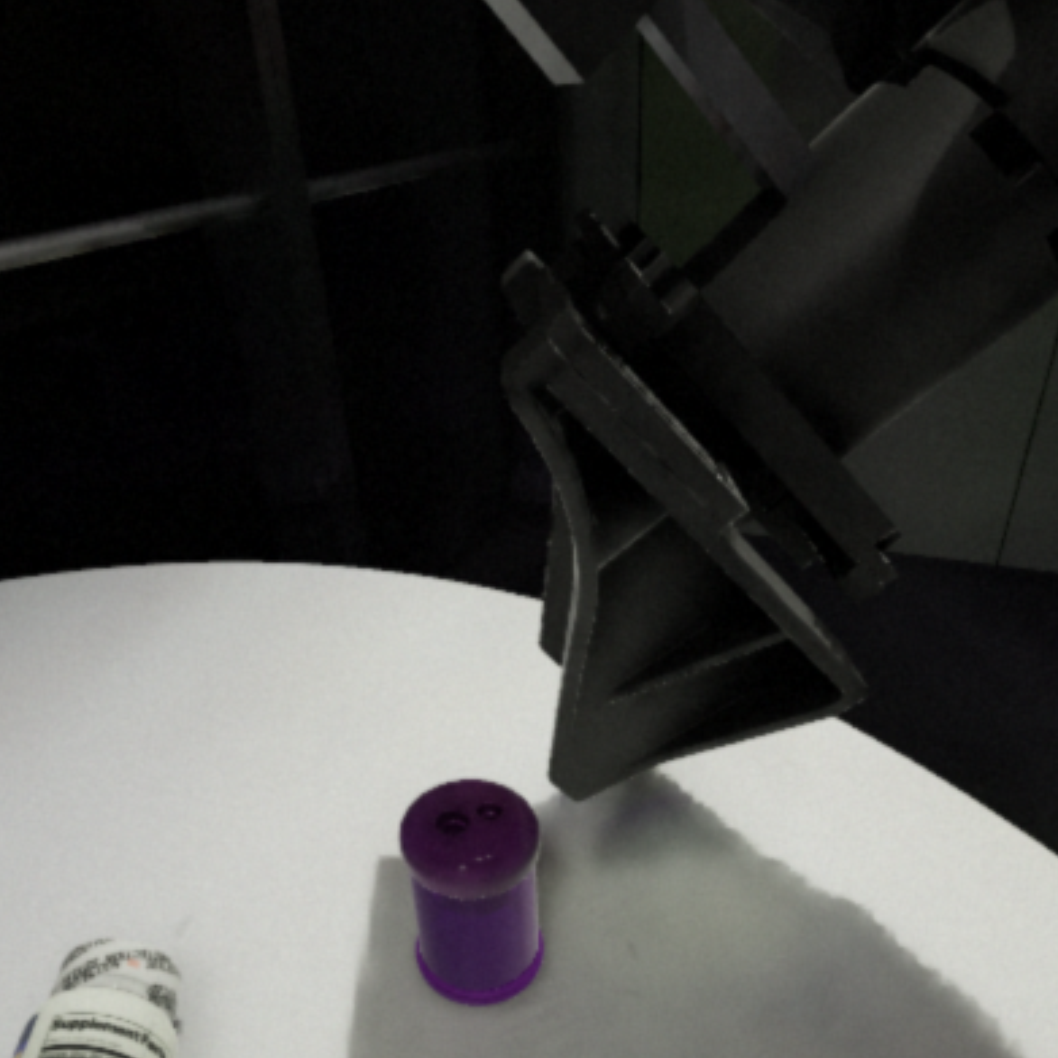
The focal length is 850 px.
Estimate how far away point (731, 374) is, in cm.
16.0
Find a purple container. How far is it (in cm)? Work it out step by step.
Pixel: (488, 959)
Opposite edges: (414, 942), (540, 933)
Span in the image = √((540 - 414)² + (942 - 933)²) = 126 px
True span ≈ 4.3 cm
Depth = focal length × true span / span in the image = 850 × 4.3 / 126 = 29.0 cm
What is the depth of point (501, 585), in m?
2.02
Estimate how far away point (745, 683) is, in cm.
19.7
